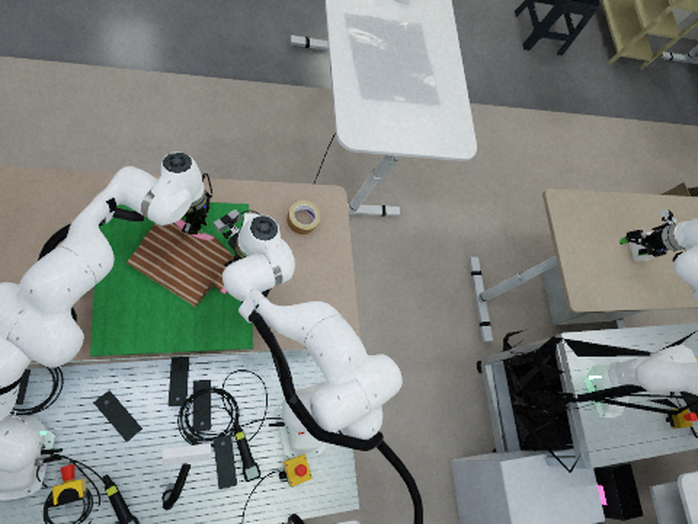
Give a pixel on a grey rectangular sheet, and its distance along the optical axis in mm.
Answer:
[378, 70], 2278 mm

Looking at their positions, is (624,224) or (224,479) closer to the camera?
(224,479)

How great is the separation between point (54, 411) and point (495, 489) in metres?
1.758

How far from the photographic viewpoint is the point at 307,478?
171.4cm

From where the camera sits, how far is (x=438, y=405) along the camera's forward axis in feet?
9.174

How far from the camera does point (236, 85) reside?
3060mm

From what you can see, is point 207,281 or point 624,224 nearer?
point 207,281

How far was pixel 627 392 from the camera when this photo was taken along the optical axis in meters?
2.035

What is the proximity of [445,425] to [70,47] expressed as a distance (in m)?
2.768

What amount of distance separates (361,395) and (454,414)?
179.8 cm

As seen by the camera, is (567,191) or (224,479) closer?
(224,479)

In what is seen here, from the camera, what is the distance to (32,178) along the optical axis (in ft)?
5.566

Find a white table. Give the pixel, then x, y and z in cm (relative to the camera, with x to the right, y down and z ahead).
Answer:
[372,131], at (9.9, -52.9, 217.6)

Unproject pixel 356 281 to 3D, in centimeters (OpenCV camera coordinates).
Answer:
(4.5, 10.6, 288.8)

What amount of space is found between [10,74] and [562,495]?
3267 mm

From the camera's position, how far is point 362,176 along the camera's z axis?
10.200 ft

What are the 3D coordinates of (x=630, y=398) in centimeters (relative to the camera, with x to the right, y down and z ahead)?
(120.0, 58.0, 222.9)

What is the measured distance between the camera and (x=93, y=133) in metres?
2.736

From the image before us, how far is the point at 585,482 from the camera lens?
2363 millimetres
